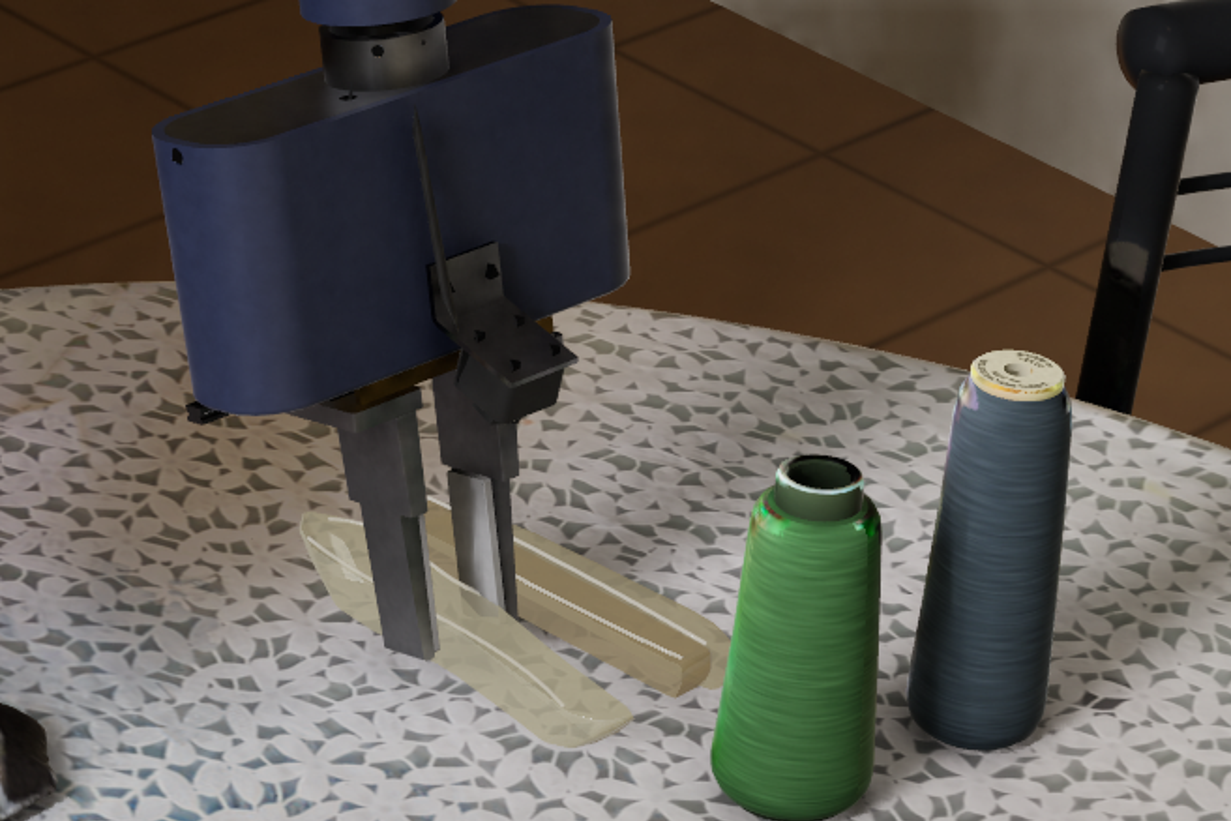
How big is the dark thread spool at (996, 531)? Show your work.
Actual size ≈ 12.7 cm
Edge pixels: (969, 749), (1019, 350)
Size in pixels = √((1019 − 969)² + (749 − 350)²) = 402 px
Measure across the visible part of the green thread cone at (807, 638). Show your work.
Actual size ≈ 4.4 cm
Edge pixels: (731, 635), (878, 641)
Size in pixels = √((878 − 731)² + (641 − 635)²) = 147 px
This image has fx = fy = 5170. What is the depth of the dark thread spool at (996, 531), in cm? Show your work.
Depth = focal length × actual size / size in pixels = 5170 × 12.7 / 402 = 163.3 cm
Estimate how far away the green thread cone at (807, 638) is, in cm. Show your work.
Depth = focal length × actual size / size in pixels = 5170 × 4.4 / 147 = 154.7 cm
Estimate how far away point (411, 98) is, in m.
1.511
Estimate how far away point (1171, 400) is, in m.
3.351
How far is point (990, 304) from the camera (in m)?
3.439
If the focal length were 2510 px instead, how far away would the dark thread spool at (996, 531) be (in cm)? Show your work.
Depth = focal length × actual size / size in pixels = 2510 × 12.7 / 402 = 79.3 cm
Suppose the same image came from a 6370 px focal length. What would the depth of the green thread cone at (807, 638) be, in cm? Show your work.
Depth = focal length × actual size / size in pixels = 6370 × 4.4 / 147 = 190.7 cm
